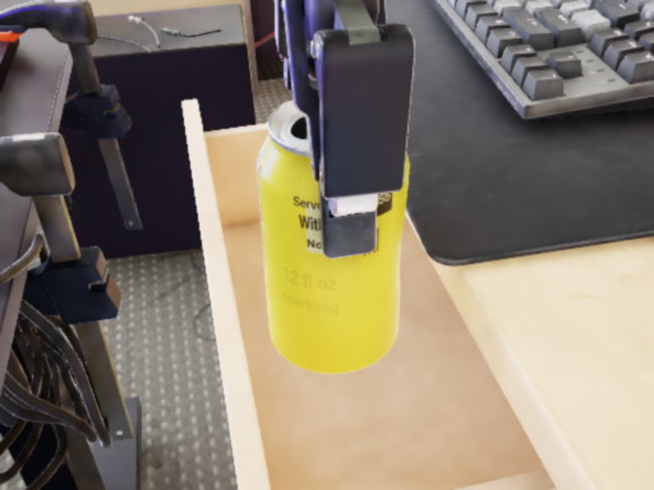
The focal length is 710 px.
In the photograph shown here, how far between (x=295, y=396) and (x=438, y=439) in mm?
97

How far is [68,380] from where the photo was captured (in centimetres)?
55.4

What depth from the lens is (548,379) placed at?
269 mm

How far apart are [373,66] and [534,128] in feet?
0.773

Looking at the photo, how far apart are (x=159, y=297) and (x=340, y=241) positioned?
48.97 inches

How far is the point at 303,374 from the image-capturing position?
483 mm

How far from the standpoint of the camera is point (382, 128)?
0.221m

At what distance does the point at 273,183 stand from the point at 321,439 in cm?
21.0

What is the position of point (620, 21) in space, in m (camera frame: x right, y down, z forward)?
(0.185, -0.142, 0.451)

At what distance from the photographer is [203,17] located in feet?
4.673

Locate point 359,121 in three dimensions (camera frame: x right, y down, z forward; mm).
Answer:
(10, -38, 218)

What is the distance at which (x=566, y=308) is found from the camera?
0.299 metres

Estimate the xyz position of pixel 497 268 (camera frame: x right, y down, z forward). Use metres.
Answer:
(0.077, 0.011, 0.321)

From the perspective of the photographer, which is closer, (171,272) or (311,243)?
(311,243)

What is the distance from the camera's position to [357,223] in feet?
0.918

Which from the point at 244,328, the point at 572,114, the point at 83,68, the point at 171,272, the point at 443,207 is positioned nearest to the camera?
the point at 443,207

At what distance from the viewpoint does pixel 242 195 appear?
24.04 inches

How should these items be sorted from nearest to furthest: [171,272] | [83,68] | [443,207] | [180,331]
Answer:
1. [443,207]
2. [83,68]
3. [180,331]
4. [171,272]

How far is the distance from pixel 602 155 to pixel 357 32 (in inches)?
9.09

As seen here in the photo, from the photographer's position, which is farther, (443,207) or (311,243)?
(443,207)

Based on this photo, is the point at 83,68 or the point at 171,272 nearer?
the point at 83,68

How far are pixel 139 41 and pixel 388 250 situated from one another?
1.159m

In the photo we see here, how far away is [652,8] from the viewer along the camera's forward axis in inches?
17.98
